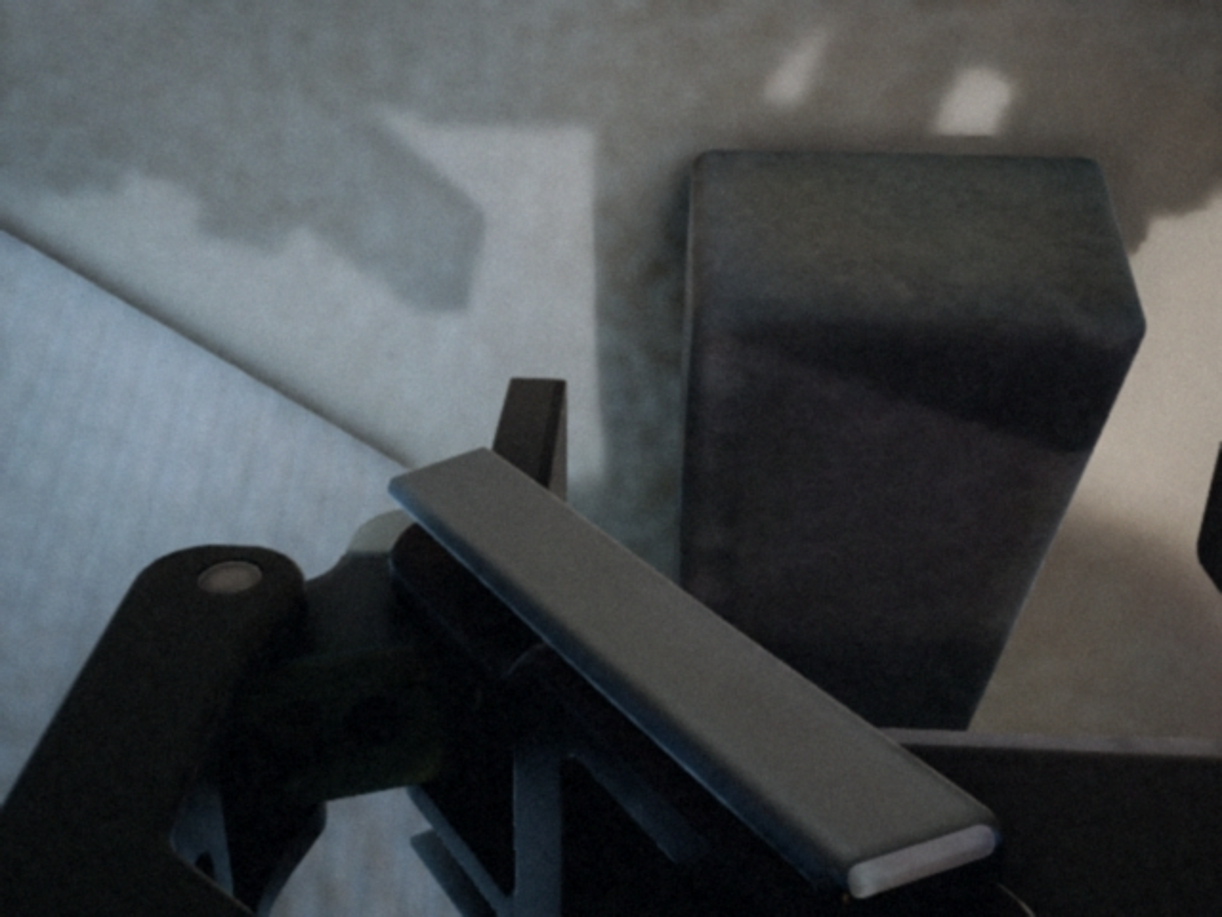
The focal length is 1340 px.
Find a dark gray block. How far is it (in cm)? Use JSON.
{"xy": [936, 358], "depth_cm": 14.7}
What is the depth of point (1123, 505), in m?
0.218
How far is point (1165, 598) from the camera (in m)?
0.240
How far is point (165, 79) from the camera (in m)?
0.157
